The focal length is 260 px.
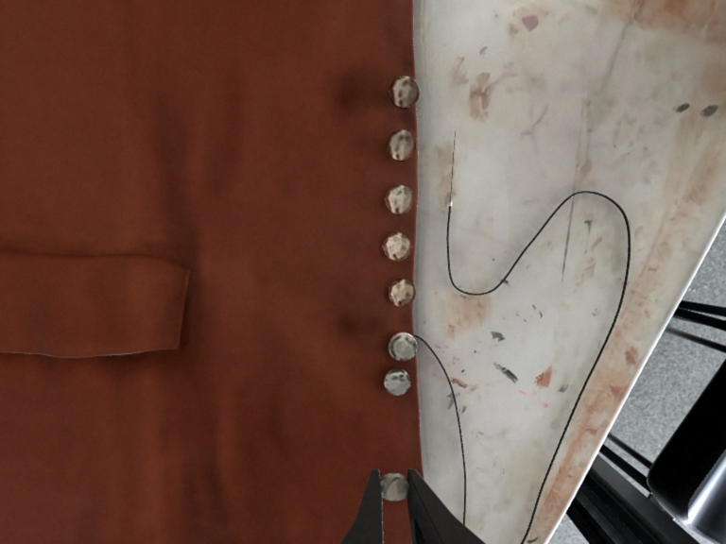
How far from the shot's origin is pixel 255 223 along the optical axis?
124mm

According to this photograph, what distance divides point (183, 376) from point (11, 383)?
83mm

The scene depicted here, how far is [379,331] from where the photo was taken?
12.9cm

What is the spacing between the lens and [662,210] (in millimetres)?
133

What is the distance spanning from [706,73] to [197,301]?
0.268 metres

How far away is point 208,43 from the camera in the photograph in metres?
0.117

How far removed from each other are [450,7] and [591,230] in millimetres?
128

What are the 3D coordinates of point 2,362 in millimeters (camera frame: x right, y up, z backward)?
(-177, -44, -130)

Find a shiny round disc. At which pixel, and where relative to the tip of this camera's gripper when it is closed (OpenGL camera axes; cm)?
[398, 488], offset (0.2, 0.1, 0.4)

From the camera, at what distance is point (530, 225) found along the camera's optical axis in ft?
0.437

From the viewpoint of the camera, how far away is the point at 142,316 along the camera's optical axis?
13.0cm

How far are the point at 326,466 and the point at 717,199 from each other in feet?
0.779

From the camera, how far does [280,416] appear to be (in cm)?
13.2

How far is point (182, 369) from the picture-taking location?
0.434 feet

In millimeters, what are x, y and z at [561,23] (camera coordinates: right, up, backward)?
(94, 117, -125)
